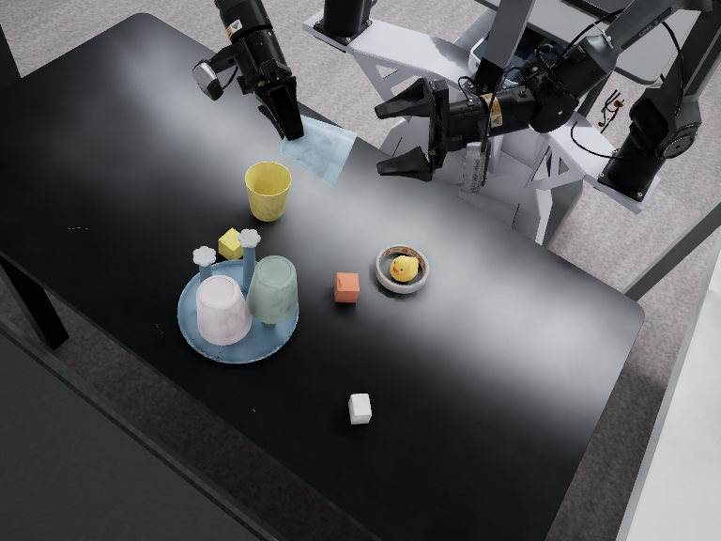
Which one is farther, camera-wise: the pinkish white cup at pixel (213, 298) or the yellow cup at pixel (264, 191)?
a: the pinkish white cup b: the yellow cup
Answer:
b
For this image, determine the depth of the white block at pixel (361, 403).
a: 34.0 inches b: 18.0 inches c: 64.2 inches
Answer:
a
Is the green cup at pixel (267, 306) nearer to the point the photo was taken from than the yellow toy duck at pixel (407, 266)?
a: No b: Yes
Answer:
b
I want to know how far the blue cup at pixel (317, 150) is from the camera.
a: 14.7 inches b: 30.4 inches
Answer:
b
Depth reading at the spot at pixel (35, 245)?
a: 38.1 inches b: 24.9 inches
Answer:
a
